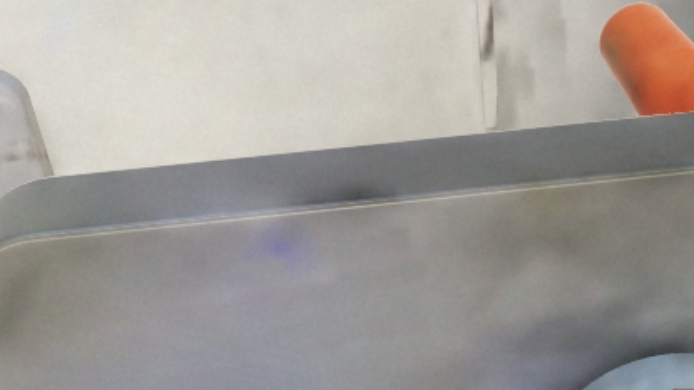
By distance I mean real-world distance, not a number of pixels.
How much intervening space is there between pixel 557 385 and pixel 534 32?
77.3 cm

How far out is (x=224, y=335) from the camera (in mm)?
218

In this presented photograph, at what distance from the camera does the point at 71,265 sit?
0.207 metres

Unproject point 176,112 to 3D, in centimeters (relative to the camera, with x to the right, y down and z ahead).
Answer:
(-14.4, -6.9, 99.3)

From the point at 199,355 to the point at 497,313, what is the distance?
56 millimetres

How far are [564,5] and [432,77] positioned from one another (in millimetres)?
125

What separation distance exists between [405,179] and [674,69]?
0.151 meters

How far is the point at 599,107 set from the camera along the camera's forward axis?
1.017 metres

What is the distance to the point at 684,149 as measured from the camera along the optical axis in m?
0.210

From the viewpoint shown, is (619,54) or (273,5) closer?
(619,54)

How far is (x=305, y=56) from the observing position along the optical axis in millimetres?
972

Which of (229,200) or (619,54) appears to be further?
(619,54)

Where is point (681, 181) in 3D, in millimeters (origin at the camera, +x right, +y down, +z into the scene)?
(59, -2, 207)

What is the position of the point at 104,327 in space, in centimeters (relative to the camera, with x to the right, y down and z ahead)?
(-4.4, 2.4, 21.5)

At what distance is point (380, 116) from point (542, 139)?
79.3cm

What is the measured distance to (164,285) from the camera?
8.30 inches

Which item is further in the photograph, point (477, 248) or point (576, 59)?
point (576, 59)

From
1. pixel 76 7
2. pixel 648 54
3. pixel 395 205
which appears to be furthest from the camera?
pixel 76 7

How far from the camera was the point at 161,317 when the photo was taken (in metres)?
0.214

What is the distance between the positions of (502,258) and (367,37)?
2.518 feet

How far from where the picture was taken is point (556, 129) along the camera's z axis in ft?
0.720

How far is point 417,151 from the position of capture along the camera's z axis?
0.217m

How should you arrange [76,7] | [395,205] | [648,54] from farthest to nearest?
1. [76,7]
2. [648,54]
3. [395,205]
